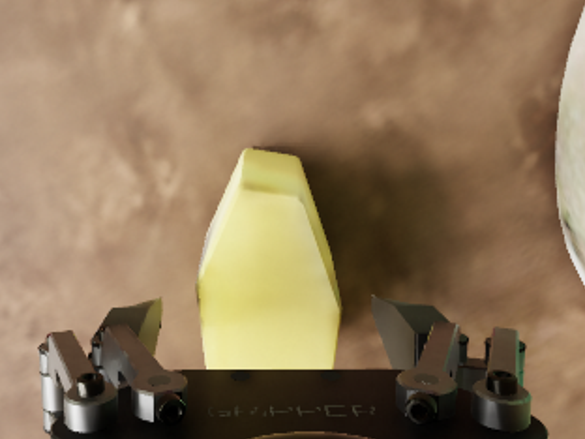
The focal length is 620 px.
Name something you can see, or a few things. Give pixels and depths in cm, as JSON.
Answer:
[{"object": "yellow foam scrap", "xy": [242, 316], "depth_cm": 21.7}]

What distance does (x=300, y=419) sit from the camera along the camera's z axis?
12.0cm

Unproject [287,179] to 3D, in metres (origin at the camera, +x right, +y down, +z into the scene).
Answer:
(-0.003, -0.014, 0.220)

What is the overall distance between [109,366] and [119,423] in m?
0.034

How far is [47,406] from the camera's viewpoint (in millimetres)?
152

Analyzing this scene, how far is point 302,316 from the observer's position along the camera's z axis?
0.721ft

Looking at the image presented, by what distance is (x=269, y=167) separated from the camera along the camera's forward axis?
0.747ft

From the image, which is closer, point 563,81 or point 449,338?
point 449,338

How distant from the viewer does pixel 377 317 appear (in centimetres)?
22.3

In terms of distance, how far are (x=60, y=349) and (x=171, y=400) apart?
1.41 inches

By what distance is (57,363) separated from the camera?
134mm

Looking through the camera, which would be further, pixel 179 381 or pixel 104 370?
pixel 104 370

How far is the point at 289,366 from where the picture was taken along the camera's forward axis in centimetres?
22.5

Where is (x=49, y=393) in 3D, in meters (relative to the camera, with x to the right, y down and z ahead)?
(-0.062, 0.044, 0.151)

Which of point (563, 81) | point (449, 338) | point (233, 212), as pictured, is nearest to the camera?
point (449, 338)

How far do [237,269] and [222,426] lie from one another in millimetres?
99

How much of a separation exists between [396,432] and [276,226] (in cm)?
10.2

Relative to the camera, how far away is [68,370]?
0.123 meters
